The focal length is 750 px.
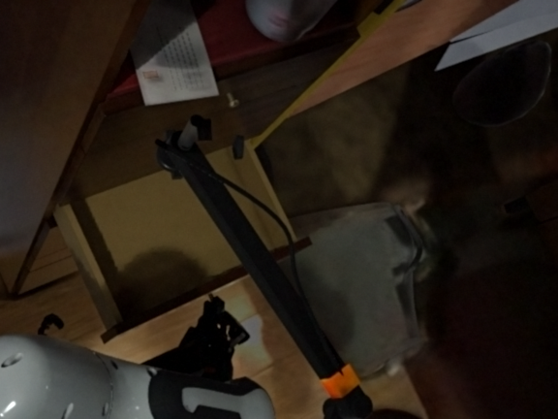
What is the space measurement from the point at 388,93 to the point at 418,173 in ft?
0.874

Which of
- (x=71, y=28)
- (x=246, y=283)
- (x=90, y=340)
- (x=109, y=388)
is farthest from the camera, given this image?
(x=246, y=283)

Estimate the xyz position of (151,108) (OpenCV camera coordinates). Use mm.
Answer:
(-140, -111, 831)

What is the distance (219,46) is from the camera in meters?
0.849

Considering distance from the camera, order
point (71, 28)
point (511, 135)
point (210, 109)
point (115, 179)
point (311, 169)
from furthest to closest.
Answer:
point (511, 135) → point (311, 169) → point (115, 179) → point (210, 109) → point (71, 28)

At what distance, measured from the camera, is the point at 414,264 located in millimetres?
2108

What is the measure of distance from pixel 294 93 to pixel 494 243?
4.734 ft

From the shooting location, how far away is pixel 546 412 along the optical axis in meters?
2.238

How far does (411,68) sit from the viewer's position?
240.1 centimetres

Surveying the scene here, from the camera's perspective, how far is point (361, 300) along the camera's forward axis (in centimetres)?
200.3

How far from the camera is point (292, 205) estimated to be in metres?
2.093

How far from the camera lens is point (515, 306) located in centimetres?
230.2

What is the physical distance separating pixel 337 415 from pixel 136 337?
4.397ft

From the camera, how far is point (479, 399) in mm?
2157

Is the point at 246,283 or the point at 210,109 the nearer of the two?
the point at 210,109

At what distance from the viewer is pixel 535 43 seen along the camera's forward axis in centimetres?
222.9

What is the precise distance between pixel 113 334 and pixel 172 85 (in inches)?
17.21

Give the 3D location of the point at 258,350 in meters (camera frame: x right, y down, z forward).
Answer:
(-0.054, 0.364, 1.945)

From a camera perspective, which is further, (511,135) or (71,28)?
(511,135)

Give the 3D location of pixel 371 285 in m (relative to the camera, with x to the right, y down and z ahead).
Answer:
(0.250, 0.206, 2.027)

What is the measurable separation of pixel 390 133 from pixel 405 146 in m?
0.062

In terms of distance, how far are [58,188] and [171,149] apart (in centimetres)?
65.4

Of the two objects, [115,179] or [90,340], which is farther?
[90,340]
